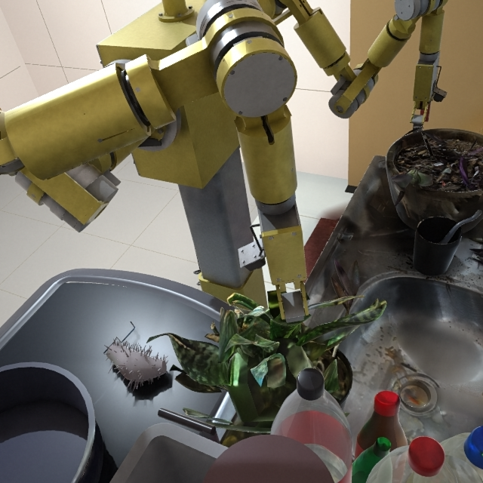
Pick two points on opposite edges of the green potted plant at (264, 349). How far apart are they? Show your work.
Actual size ~ 21.7 cm
Endpoints: (257, 432), (269, 291)
Apparent size = sqrt((269 - 257)**2 + (432 - 291)**2) = 142 px
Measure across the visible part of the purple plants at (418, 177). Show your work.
Actual size ~ 7.4 cm
Endpoints: (397, 183), (431, 175)
Apparent size = sqrt((431 - 397)**2 + (183 - 175)**2) = 35 px
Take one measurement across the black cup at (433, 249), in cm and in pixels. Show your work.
Actual size ~ 13.2 cm
Endpoints: (425, 275), (444, 217)
Apparent size = sqrt((444 - 425)**2 + (275 - 217)**2) = 61 px
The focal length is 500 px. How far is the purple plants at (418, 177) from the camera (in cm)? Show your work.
Distance = focal length * actual size / apparent size = 500 * 7.4 / 35 = 105.7 cm
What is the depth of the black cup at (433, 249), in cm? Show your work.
Distance = focal length * actual size / apparent size = 500 * 13.2 / 61 = 108.2 cm
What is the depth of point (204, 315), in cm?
112.4
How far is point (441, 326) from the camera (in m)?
1.10
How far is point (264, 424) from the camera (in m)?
0.78
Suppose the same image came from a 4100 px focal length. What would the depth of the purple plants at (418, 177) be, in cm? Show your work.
Distance = focal length * actual size / apparent size = 4100 * 7.4 / 35 = 866.9 cm
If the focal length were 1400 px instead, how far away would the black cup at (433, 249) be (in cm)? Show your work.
Distance = focal length * actual size / apparent size = 1400 * 13.2 / 61 = 303.0 cm
